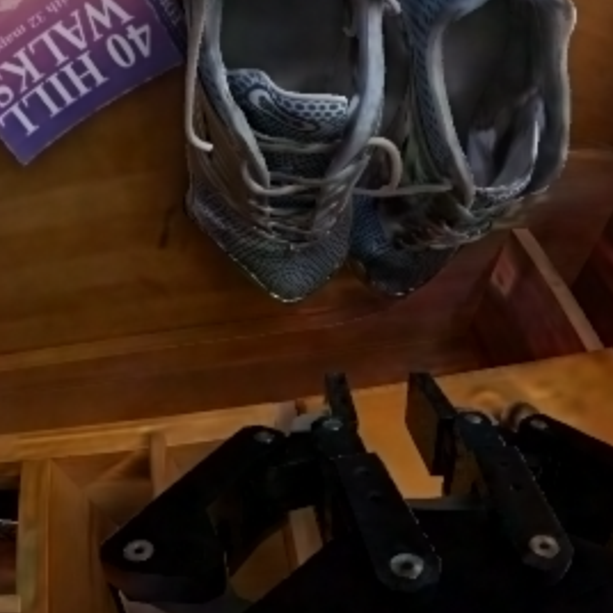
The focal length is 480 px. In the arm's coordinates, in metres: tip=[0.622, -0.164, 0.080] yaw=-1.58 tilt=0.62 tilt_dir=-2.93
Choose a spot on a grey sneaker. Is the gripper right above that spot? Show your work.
Grey sneaker: pixel (287, 110)
Going straight down, the gripper lands at: (318, 222)
Error right in the image ≈ -0.019 m
Error up in the image ≈ 0.073 m
Image right, in the arm's axes = (cos(yaw), sin(yaw)) = (cos(-1.58), sin(-1.58)) = (-0.009, -1.000)
Image up, in the arm's axes = (-sin(yaw), cos(yaw)) = (1.000, -0.009)
Move = error right × image right + error up × image up = -0.019 × (-0.009, -1.000) + 0.073 × (1.000, -0.009) = (0.073, 0.018) m
Target = tip + move = (0.622, -0.164) + (0.073, 0.018) = (0.695, -0.146) m
Length of the move = √(0.073² + 0.018²) = 0.075 m
Lined up (within 0.02 m)? 0.075 ≥ 0.02, so no
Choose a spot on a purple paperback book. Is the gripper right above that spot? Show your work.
Purple paperback book: pixel (83, 3)
Going straight down, the gripper lands at: (318, 222)
Error right in the image ≈ -0.102 m
Error up in the image ≈ 0.110 m
Image right, in the arm's axes = (cos(yaw), sin(yaw)) = (cos(-1.58), sin(-1.58)) = (-0.009, -1.000)
Image up, in the arm's axes = (-sin(yaw), cos(yaw)) = (1.000, -0.009)
Move = error right × image right + error up × image up = -0.102 × (-0.009, -1.000) + 0.110 × (1.000, -0.009) = (0.111, 0.101) m
Target = tip + move = (0.622, -0.164) + (0.111, 0.101) = (0.733, -0.063) m
Length of the move = √(0.111² + 0.101²) = 0.150 m
Lined up (within 0.02 m)? 0.150 ≥ 0.02, so no
